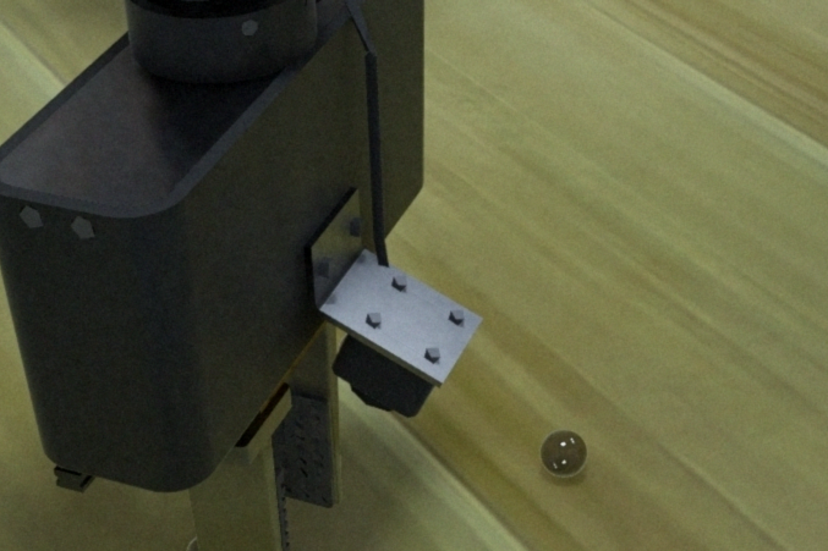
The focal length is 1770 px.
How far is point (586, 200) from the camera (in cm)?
65.9
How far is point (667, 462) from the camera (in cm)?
54.1
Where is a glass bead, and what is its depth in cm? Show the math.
Pixel: (568, 461)
Edges: (546, 436), (580, 470)
Span in pixels = √((580 − 546)² + (470 − 436)²) = 48 px
Actual span ≈ 1.4 cm
Distance = focal length × actual span ÷ span in pixels = 1770 × 1.4 ÷ 48 = 51.6 cm
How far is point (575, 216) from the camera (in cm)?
65.1
